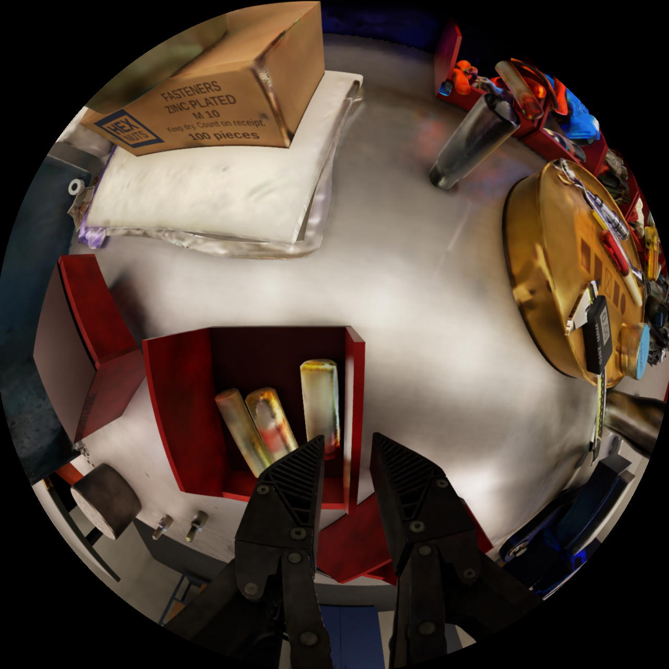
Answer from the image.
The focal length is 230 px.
Let me know the depth of point column 286, row 535.
Answer:
The depth is 52 millimeters.
Between the pale tube at column 322, row 399 and the grey cylinder at column 125, row 490, what's the distance?
Answer:
The distance is about 320 millimeters.
What's the camera's distance to the red parts bin at column 88, row 382?
Answer:
86 millimeters.
Need depth of the grey cylinder at column 125, row 490 from the camera.
Answer:
Estimated at 168 millimeters.
Is the pale tube at column 322, row 399 more in the foreground than point column 266, row 284?
Answer:
Yes
Point column 161, row 193 vs point column 395, row 448: is the first one nearer the camera?
Answer:
No
Let me know the depth of point column 596, row 349.
Answer:
101 millimeters.
